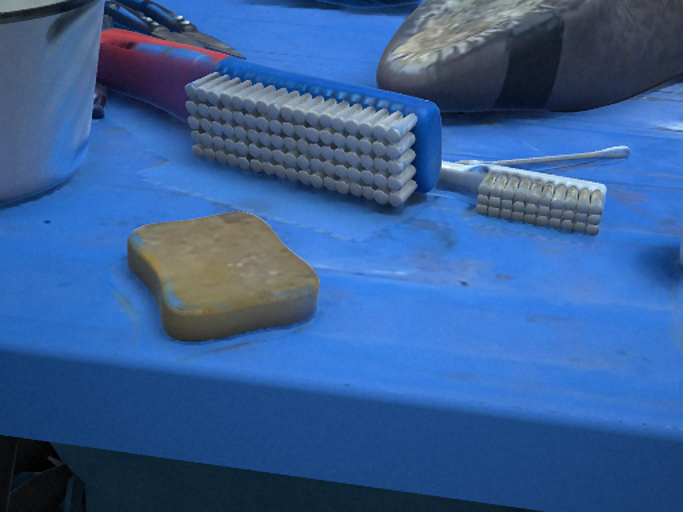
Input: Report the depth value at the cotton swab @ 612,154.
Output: 417 mm.
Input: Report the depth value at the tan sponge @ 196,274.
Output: 296 mm.
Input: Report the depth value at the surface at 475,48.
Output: 424 mm.
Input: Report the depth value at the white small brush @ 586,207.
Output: 352 mm.
